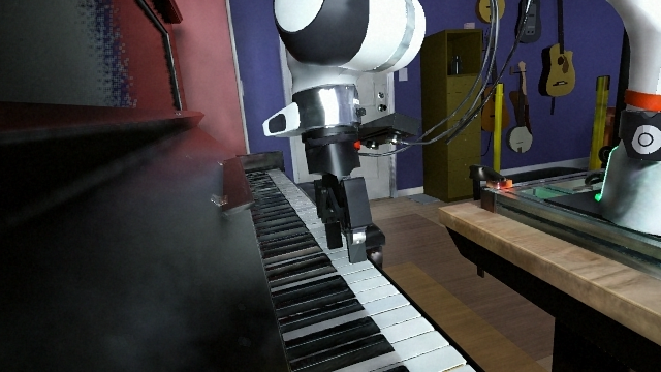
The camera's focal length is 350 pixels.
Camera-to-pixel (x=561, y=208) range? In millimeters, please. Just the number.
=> 526
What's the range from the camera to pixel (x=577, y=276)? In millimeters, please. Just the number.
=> 415
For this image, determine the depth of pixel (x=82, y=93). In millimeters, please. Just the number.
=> 363
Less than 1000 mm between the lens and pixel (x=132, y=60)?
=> yes
